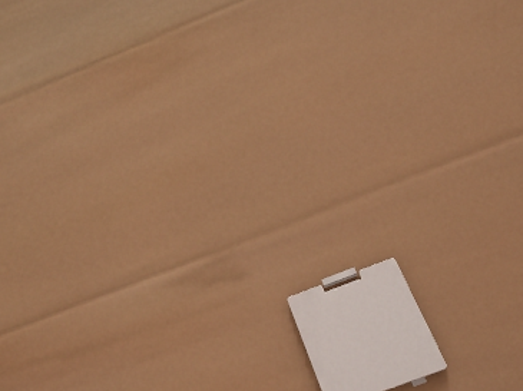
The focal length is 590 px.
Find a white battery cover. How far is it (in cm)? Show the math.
Position in the image: (383, 322)
Endpoints: (343, 272), (388, 389)
Span in pixels = √((388 - 343)² + (389 - 272)²) = 125 px
True span ≈ 6.2 cm
Distance = focal length · true span / span in pixels = 590 · 6.2 / 125 = 29.3 cm
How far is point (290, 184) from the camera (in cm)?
33.7
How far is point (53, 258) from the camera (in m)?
0.358
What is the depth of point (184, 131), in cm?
37.0
